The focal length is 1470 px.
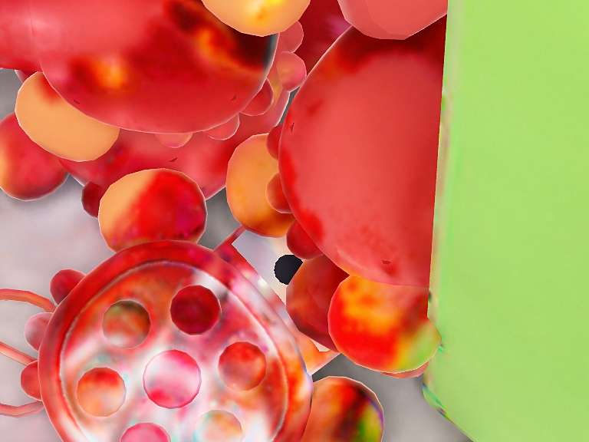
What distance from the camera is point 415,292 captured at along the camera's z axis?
0.398 metres

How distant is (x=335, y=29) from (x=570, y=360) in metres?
0.189

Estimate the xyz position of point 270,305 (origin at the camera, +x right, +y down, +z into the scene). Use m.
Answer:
(-0.007, 0.025, 0.443)

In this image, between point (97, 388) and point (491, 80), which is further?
point (97, 388)

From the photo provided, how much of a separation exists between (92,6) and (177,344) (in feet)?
0.335

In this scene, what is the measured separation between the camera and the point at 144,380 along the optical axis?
17.14 inches

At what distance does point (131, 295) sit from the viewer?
1.442ft

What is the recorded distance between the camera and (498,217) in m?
0.309

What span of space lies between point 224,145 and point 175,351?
6.8 cm

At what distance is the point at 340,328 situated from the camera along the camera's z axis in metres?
0.405

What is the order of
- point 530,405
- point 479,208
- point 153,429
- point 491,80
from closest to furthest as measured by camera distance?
point 491,80
point 479,208
point 530,405
point 153,429

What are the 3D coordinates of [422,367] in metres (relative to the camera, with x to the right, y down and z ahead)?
(0.038, 0.043, 0.431)

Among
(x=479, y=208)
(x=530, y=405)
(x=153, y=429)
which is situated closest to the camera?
(x=479, y=208)

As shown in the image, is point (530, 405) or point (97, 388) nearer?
point (530, 405)

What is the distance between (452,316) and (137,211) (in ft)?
0.371

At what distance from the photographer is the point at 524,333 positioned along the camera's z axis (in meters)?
0.351

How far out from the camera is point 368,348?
400mm

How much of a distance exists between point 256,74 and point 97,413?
0.359 ft

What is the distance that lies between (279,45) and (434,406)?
12.5cm

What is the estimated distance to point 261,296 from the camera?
0.442m

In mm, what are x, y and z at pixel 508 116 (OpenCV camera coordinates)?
(39, -19, 270)

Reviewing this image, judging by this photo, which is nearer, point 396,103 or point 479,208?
point 479,208

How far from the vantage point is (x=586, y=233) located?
28.4 cm
